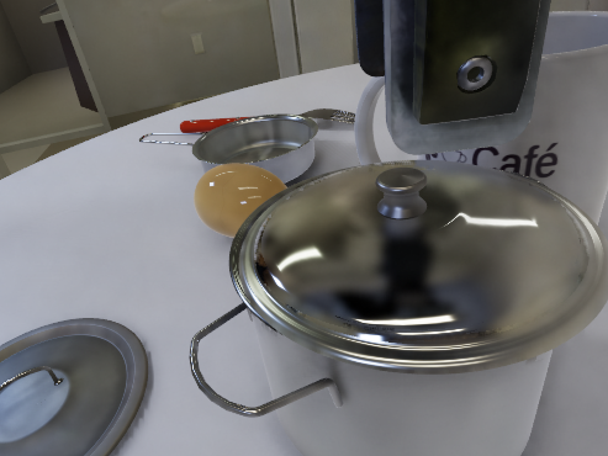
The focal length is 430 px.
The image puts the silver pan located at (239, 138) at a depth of 375mm.
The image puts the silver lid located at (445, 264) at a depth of 100mm.
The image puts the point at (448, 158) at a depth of 195mm.
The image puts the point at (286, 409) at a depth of 133mm.
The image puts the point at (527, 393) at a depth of 115mm.
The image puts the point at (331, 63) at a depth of 1392mm.
